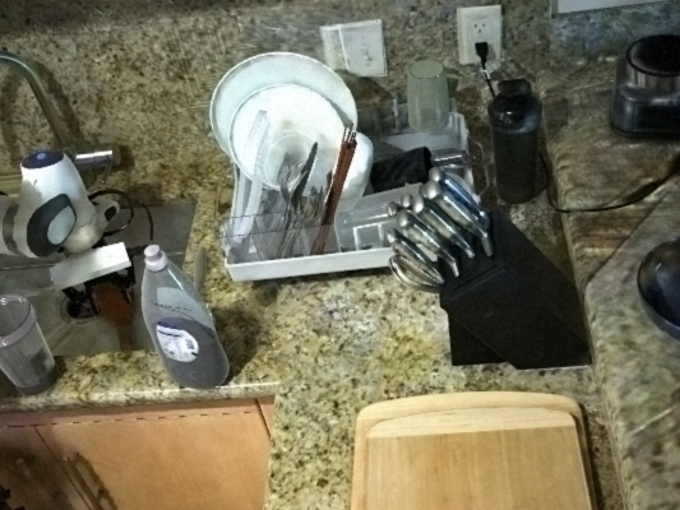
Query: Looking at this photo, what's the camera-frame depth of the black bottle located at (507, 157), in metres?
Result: 1.50 m
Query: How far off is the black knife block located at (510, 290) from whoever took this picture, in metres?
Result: 1.20 m
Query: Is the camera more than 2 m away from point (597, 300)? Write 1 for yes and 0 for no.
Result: 0
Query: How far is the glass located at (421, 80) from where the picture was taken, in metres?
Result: 1.57 m
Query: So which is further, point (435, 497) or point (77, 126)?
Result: Point (77, 126)
